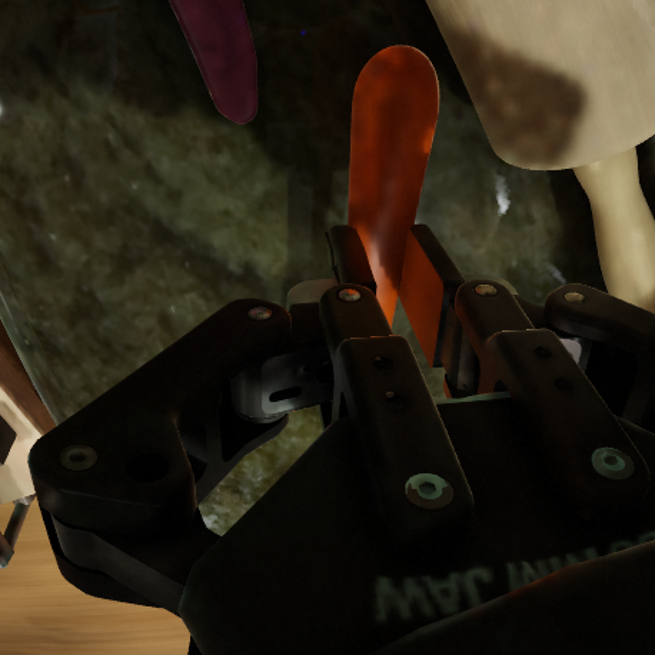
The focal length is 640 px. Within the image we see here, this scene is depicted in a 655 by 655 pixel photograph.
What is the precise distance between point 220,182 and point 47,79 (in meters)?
0.067

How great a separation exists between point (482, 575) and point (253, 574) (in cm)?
2.6

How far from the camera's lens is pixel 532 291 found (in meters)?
0.239

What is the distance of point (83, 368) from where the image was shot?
0.235 m

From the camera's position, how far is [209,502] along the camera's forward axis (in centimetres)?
27.9

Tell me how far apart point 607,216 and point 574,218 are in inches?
1.65

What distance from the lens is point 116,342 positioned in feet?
0.756

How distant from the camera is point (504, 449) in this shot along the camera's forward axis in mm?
91

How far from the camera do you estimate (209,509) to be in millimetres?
281

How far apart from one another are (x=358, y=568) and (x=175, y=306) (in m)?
0.167

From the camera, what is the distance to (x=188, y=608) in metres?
0.069

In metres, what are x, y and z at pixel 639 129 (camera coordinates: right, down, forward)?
(0.080, -0.045, 0.143)

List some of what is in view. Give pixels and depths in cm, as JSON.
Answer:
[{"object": "rolling pin", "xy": [525, 7], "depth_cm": 12.9}, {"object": "orange knife", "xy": [396, 97], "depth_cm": 14.3}]

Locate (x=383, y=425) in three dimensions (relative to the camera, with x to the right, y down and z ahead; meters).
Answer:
(0.008, 0.013, 0.086)

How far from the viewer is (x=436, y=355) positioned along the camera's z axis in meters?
0.145
